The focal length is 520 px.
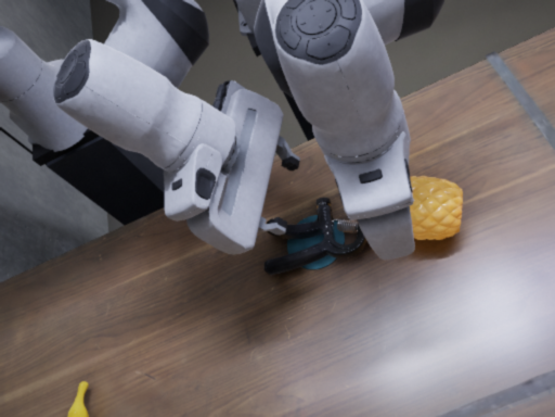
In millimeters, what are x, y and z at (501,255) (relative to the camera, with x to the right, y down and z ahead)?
(288, 61, 669)

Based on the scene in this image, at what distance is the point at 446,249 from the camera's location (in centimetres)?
69.8

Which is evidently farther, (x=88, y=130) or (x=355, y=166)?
(x=88, y=130)

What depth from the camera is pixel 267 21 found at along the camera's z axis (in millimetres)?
476

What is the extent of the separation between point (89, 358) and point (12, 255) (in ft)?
2.818

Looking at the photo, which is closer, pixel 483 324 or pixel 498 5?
pixel 483 324

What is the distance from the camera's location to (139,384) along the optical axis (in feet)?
2.492

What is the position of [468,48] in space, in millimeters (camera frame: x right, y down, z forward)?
(711, -594, 1930)

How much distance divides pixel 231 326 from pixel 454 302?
1.019 feet

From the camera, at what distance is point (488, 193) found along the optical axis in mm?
714

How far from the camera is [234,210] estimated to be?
22.84 inches

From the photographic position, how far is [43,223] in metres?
1.723

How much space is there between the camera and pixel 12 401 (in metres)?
0.823

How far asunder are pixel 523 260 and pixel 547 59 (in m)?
0.329

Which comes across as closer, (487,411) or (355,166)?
(355,166)

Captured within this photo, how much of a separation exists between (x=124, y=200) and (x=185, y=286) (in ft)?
1.581

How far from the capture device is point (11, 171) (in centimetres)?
167.4

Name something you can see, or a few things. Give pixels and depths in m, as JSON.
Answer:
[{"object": "black hand grip exerciser", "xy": [323, 214], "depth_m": 0.762}, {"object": "yellow toy banana", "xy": [81, 409], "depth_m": 0.741}]
